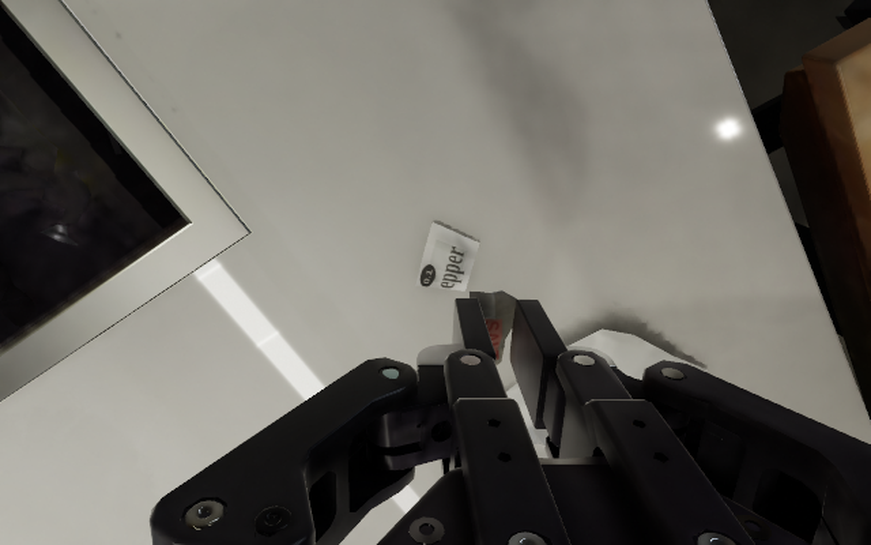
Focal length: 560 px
Input: How far away does the small paper packet at pixel (444,255) sit from the point where this was shot? Tell me briefly.
Output: 23.8 centimetres.
Input: Would the small paper packet at pixel (444,255) go between two walls 1 centimetre apart?
Output: no
